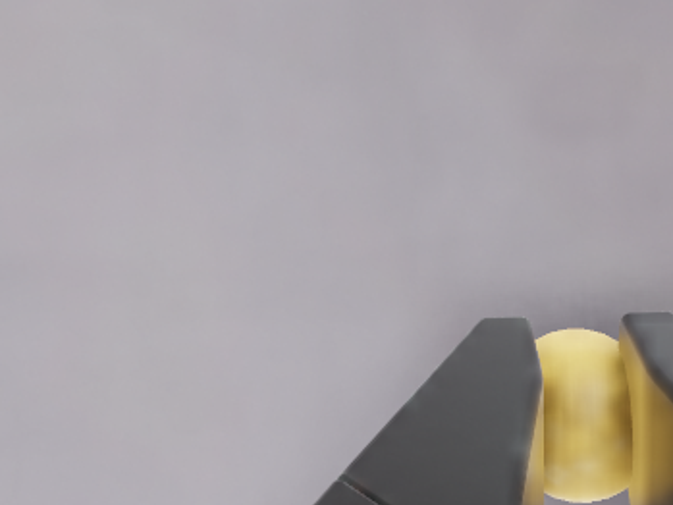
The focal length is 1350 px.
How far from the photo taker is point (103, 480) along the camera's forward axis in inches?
5.64

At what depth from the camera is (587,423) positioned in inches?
4.00

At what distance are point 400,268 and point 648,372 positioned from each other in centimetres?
4.7

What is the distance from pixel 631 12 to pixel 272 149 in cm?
3.9

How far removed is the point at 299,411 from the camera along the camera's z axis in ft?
0.46

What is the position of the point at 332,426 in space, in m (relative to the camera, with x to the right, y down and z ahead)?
(0.000, 0.018, 0.140)

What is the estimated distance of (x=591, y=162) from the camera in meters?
0.14

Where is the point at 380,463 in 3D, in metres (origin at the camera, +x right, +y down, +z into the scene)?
(0.003, 0.012, 0.079)

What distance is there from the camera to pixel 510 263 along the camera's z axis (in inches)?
5.38

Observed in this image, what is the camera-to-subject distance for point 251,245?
13.8 cm

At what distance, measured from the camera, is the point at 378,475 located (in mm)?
77

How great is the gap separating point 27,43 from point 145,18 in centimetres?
1.2

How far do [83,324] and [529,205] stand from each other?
0.05m

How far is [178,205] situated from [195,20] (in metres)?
0.02

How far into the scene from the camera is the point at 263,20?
0.444ft

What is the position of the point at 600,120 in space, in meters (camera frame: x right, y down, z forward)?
(0.027, -0.013, 0.134)

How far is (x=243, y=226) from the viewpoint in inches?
5.44
